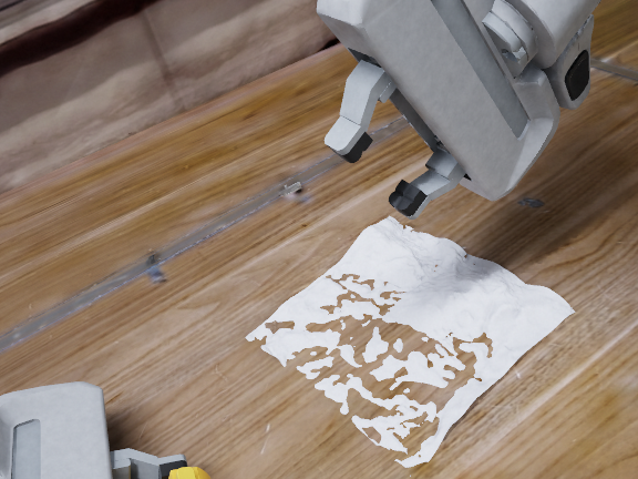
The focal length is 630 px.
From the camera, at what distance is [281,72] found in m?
0.917

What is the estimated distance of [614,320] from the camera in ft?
1.552

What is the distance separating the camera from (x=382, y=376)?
47.4cm

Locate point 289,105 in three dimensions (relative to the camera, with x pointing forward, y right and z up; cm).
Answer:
(83.4, -3.9, 17.7)

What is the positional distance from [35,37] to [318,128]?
1.091ft

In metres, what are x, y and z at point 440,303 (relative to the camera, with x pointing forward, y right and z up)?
(0.511, 0.100, -0.052)

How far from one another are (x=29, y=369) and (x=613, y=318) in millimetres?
483

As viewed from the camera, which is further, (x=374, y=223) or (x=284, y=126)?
(x=284, y=126)

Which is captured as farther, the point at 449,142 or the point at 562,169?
the point at 562,169

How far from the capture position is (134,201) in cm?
72.2

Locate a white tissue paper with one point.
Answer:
[485, 295]

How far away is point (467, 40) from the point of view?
343 mm

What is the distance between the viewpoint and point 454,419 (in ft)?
1.408

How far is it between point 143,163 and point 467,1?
0.546m

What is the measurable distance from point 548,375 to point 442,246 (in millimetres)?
157

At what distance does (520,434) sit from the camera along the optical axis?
1.368 feet

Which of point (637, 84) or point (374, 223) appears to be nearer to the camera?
point (374, 223)

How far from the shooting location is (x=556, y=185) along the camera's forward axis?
1.999 ft
